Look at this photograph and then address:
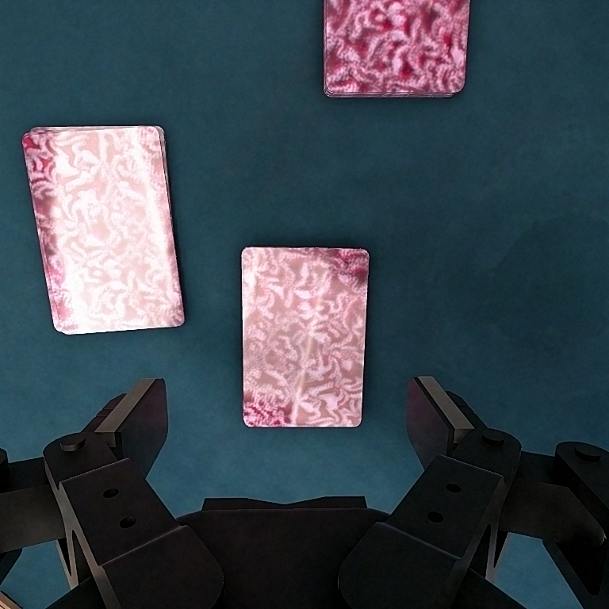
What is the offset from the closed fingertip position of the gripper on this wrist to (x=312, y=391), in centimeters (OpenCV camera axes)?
(1.0, 0.9, 5.9)

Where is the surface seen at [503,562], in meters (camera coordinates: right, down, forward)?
(0.110, 0.142, 0.240)

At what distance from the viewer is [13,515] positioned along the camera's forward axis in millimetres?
92

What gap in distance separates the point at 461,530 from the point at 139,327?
0.17 m

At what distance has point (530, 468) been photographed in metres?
0.10

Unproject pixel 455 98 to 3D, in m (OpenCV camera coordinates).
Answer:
(0.065, -0.089, 0.188)

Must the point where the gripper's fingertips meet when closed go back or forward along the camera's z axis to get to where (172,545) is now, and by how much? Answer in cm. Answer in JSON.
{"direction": "back", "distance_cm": 9.0}

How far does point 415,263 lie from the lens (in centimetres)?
20.3

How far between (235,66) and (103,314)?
0.12 meters

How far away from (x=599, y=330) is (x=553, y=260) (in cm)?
4.3

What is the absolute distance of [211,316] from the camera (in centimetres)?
20.6

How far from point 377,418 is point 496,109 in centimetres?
15.2

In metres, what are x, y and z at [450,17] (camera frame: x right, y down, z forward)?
(0.058, -0.115, 0.174)

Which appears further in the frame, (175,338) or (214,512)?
(175,338)

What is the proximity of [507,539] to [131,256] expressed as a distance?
6.80 inches

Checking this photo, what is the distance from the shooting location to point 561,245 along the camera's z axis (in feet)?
0.67

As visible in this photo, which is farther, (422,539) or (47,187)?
(47,187)

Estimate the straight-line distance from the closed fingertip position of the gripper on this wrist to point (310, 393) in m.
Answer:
0.06

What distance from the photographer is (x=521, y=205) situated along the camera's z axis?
198 millimetres

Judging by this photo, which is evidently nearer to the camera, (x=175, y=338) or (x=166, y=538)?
(x=166, y=538)

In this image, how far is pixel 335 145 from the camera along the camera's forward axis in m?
0.19

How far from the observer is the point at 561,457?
95 mm

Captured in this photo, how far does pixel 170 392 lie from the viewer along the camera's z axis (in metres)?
0.21

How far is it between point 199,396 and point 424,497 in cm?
15.8

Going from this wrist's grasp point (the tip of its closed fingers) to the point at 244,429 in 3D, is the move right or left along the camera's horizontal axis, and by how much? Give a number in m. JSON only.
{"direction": "left", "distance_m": 0.024}
